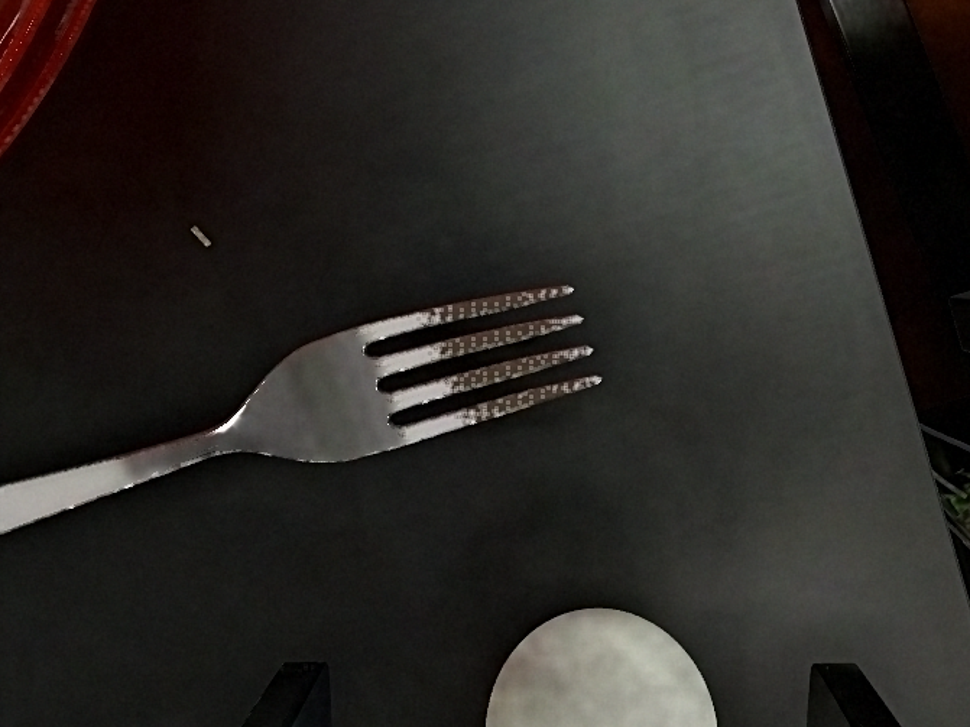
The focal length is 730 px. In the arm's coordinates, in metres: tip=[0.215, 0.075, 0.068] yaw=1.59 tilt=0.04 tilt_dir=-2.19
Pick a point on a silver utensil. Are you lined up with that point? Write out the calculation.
Silver utensil: at (333, 395)
Spot straight below the gripper: (569, 635)
Gap right in the image ≈ -0.045 m
Gap up in the image ≈ 0.048 m
Image right, in the arm's axes = (cos(yaw), sin(yaw)) = (cos(1.59), sin(1.59)) = (-0.019, 1.000)
Image up, in the arm's axes = (-sin(yaw), cos(yaw)) = (-1.000, -0.019)
Move = gap right × image right + gap up × image up = -0.045 × (-0.019, 1.000) + 0.048 × (-1.000, -0.019) = (-0.047, -0.046) m
New position = tip + move = (0.215, 0.075) + (-0.047, -0.046) = (0.168, 0.029) m
Distance to move = √((-0.047)² + (-0.046)²) = 0.066 m
Lined up (within 0.02 m)? 0.066 ≥ 0.02, so no
